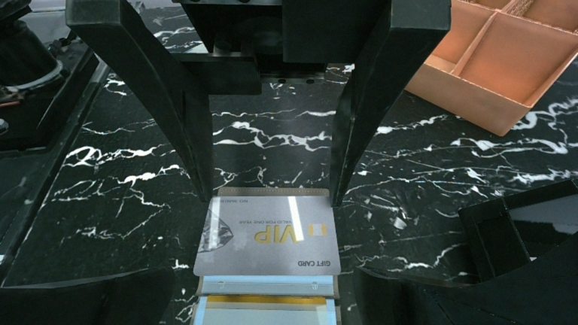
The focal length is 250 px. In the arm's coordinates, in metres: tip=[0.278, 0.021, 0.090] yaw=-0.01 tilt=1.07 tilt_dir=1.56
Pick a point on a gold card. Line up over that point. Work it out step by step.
Gold card: pixel (228, 299)
Where the gripper would land: (270, 273)
Offset right in the picture ~ -0.033 m
Offset up in the picture ~ -0.007 m
Picture right, in the arm's axes = (cos(yaw), sin(yaw)) = (cos(-0.01), sin(-0.01)) = (1.000, -0.010)
Picture up, in the arm's axes = (-sin(yaw), cos(yaw)) = (0.010, 1.000)
Move = offset right * picture right + offset up * picture up = -0.033 * (1.000, -0.010) + (-0.007) * (0.010, 1.000) = (-0.033, -0.007) m
Goal = tip + move = (0.278, 0.021) + (-0.033, -0.007) = (0.245, 0.014) m
Distance to move = sqrt((-0.033)**2 + (-0.007)**2) = 0.034 m
Lined up before the move (within 0.02 m)? 0.034 >= 0.02, so no
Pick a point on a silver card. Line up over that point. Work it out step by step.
Silver card: pixel (304, 229)
Where the gripper would land: (270, 273)
Offset right in the picture ~ 0.021 m
Offset up in the picture ~ 0.026 m
Picture right, in the arm's axes = (cos(yaw), sin(yaw)) = (cos(-0.01), sin(-0.01)) = (1.000, -0.010)
Picture up, in the arm's axes = (-sin(yaw), cos(yaw)) = (0.010, 1.000)
Move = offset right * picture right + offset up * picture up = 0.021 * (1.000, -0.010) + 0.026 * (0.010, 1.000) = (0.021, 0.026) m
Goal = tip + move = (0.278, 0.021) + (0.021, 0.026) = (0.299, 0.047) m
Distance to move = sqrt(0.021**2 + 0.026**2) = 0.033 m
Lined up before the move (within 0.02 m)? 0.033 >= 0.02, so no
